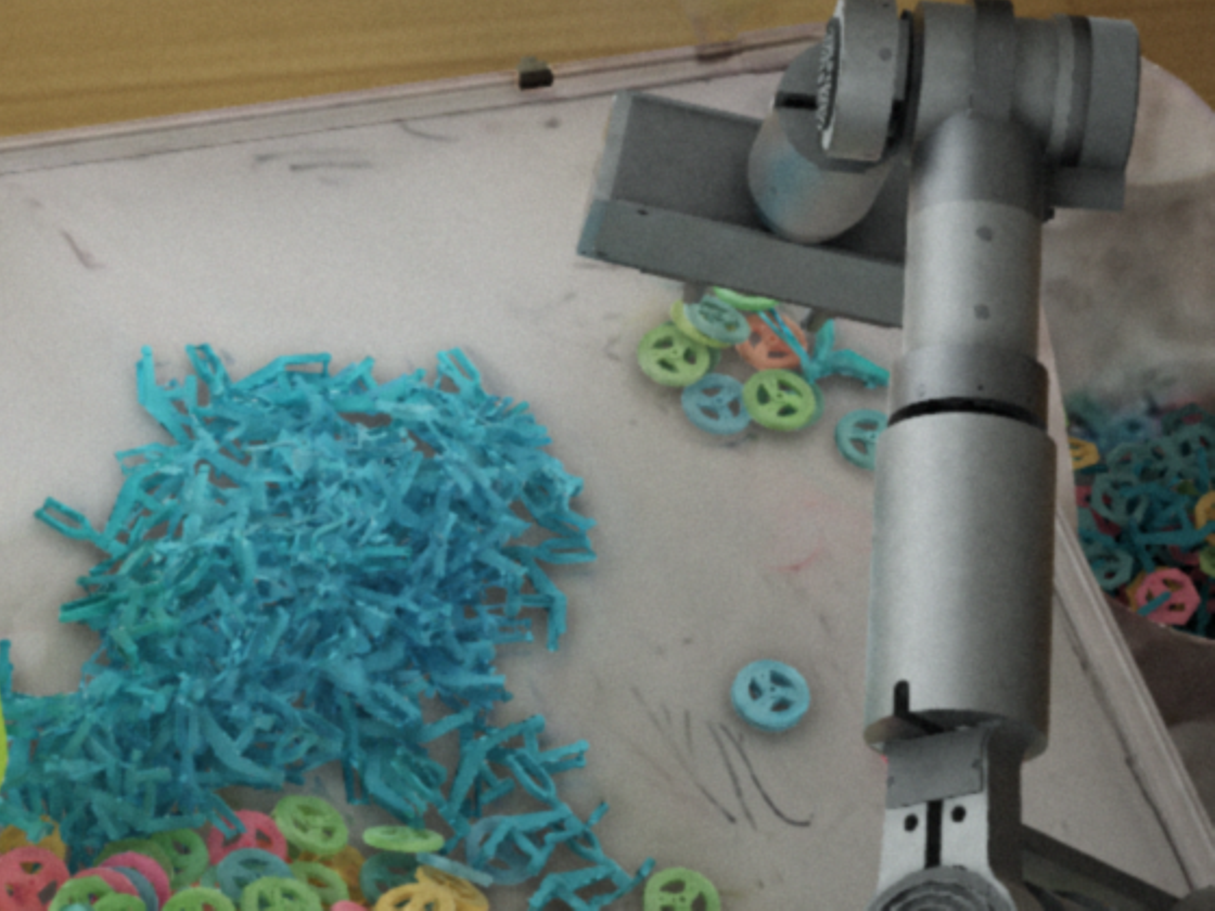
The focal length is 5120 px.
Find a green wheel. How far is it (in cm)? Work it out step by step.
Pixel: (691, 376)
Edges: (642, 337), (701, 377)
Span in the image = sqrt((701 - 642)^2 + (377 - 337)^2) = 71 px
True span ≈ 3.0 cm
Depth = focal length * true span / span in the image = 5120 * 3.0 / 71 = 216.3 cm
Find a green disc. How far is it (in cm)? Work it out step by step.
Pixel: (704, 886)
Edges: (642, 889), (715, 889)
Span in the image = 715 - 642 = 73 px
True span ≈ 2.9 cm
Depth = focal length * true span / span in the image = 5120 * 2.9 / 73 = 203.4 cm
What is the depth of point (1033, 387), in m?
1.674
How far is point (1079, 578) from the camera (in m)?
2.087
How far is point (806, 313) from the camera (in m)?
2.019
